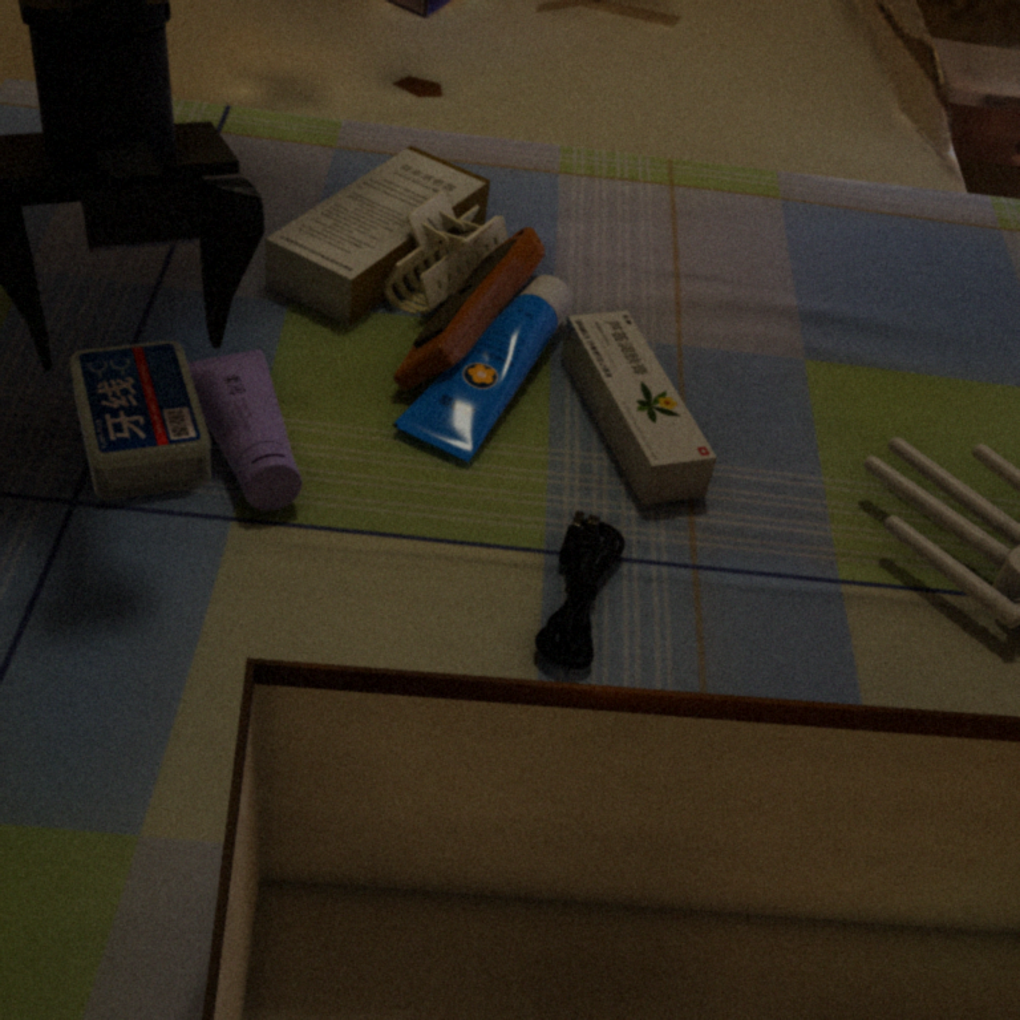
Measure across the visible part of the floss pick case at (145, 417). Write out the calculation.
Actual span ≈ 5.7 cm
Edges: (81, 427), (201, 409)
Apparent span = √((201 − 81)² + (427 − 409)²) = 121 px
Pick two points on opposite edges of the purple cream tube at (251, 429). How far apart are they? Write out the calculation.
Actual span ≈ 3.4 cm
Edges: (216, 440), (282, 420)
Apparent span = √((282 − 216)² + (440 − 420)²) = 69 px
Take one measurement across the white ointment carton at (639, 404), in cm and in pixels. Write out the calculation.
Actual span ≈ 4.4 cm
Edges: (599, 426), (673, 386)
Apparent span = √((673 − 599)² + (426 − 386)²) = 84 px
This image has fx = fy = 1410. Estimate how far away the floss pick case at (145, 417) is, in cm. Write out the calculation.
Depth = focal length × actual span / apparent span = 1410 × 5.7 / 121 = 66.4 cm
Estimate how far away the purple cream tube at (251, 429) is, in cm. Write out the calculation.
Depth = focal length × actual span / apparent span = 1410 × 3.4 / 69 = 69.5 cm
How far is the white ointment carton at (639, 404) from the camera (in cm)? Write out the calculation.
Depth = focal length × actual span / apparent span = 1410 × 4.4 / 84 = 73.9 cm
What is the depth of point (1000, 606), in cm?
66.3
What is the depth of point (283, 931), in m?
0.522
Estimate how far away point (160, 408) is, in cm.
68.4
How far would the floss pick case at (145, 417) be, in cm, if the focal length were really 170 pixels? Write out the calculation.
Depth = focal length × actual span / apparent span = 170 × 5.7 / 121 = 8.0 cm
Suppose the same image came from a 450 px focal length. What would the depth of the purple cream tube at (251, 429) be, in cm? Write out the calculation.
Depth = focal length × actual span / apparent span = 450 × 3.4 / 69 = 22.2 cm
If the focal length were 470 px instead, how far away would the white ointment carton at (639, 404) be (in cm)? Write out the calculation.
Depth = focal length × actual span / apparent span = 470 × 4.4 / 84 = 24.6 cm
